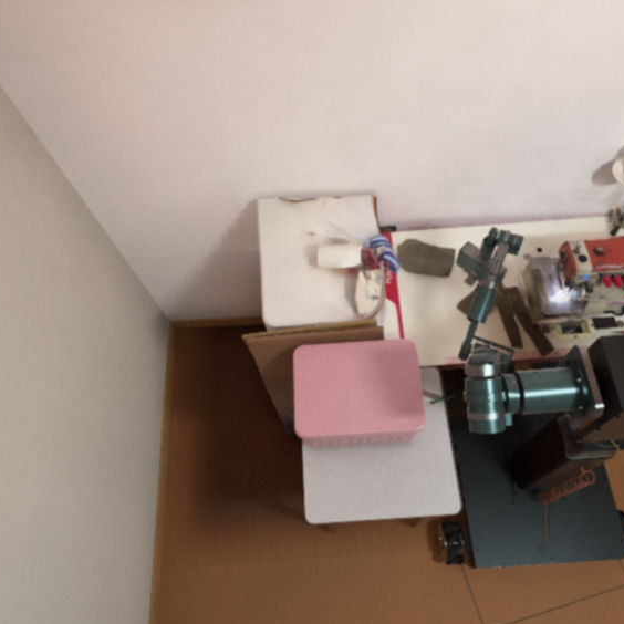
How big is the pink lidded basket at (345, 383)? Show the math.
True span ≈ 35.5 cm
Opposite edges: (294, 392), (421, 385)
Apparent span = √((421 - 294)² + (392 - 385)²) = 127 px
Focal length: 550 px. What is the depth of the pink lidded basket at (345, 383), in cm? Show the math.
Depth = focal length × true span / apparent span = 550 × 35.5 / 127 = 153.7 cm
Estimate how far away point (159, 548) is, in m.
2.273
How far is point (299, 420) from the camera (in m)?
1.501
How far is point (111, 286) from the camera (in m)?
2.033
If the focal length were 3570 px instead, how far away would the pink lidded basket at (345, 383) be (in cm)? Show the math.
Depth = focal length × true span / apparent span = 3570 × 35.5 / 127 = 997.9 cm
